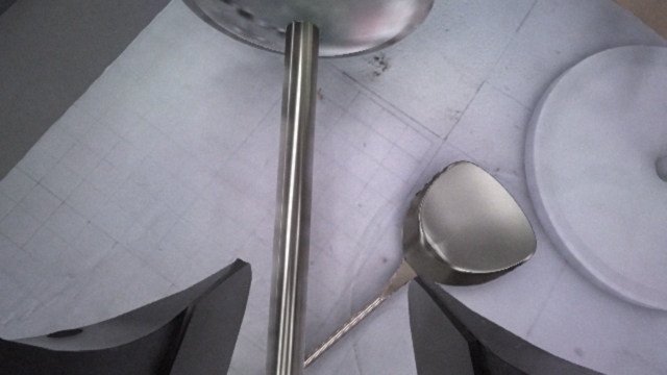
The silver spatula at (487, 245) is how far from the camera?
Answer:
0.252 m.
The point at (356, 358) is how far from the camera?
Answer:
0.249 m.
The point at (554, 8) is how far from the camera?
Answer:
0.312 m.
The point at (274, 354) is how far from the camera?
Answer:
0.175 m.
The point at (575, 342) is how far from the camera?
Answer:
0.260 m.
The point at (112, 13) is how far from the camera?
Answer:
0.990 m.
